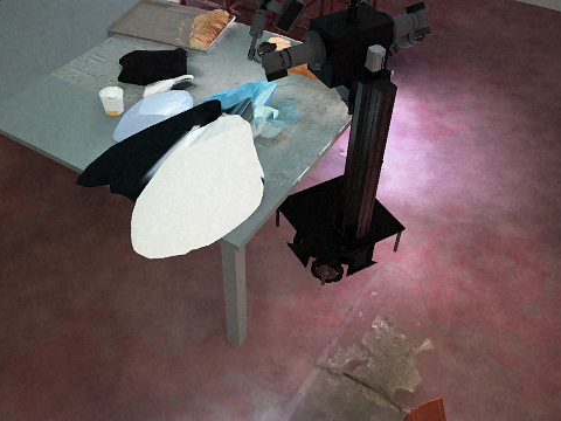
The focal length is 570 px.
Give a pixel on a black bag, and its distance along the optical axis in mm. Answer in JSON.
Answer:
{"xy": [154, 66], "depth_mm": 2858}

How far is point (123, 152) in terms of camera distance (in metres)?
2.314

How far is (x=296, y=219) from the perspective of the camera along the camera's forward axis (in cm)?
298.9

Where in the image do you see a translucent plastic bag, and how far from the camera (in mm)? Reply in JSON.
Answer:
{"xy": [274, 130], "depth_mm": 2568}

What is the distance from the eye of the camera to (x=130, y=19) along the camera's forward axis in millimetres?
3375

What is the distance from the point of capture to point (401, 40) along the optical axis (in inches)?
106.01

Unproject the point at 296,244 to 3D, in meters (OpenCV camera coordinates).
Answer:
(0.085, 0.187, 3.107)

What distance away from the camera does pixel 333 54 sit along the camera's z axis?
7.433ft

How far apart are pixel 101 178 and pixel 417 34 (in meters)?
1.486

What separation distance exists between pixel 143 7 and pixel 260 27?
1289 millimetres

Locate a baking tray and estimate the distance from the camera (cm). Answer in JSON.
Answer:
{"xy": [149, 15], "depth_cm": 341.1}

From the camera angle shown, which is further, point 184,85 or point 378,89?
point 184,85

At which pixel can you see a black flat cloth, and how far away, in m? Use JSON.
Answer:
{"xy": [127, 170], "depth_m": 2.238}

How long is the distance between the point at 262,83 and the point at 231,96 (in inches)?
7.36

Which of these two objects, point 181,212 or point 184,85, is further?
point 184,85

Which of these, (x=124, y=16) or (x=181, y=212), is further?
(x=124, y=16)

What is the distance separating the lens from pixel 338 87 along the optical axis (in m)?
2.465

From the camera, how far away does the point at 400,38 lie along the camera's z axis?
2.709 m

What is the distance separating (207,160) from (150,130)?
0.984ft

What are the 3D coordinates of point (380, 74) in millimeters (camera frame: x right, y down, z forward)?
(400, -546, 2308)

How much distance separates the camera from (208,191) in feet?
7.177
